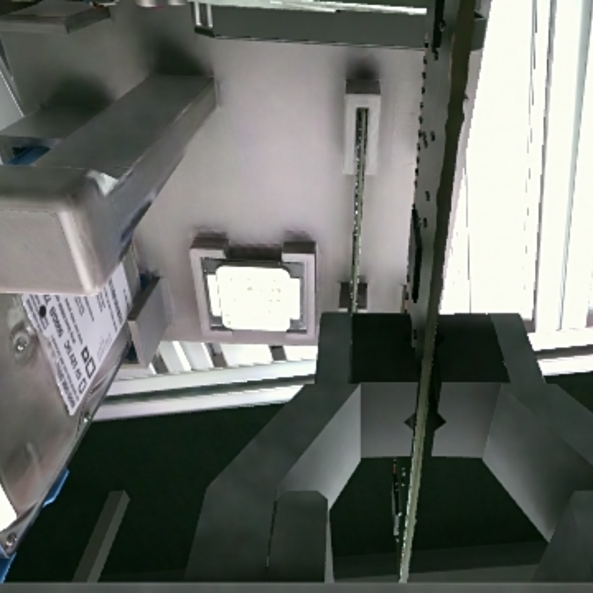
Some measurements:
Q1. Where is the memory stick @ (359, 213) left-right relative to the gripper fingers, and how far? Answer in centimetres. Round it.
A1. 1 centimeter to the left

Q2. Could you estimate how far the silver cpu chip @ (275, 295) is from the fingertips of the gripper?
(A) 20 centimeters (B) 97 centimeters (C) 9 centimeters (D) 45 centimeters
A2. A

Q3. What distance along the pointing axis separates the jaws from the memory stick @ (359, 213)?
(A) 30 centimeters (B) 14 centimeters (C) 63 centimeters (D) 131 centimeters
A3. B

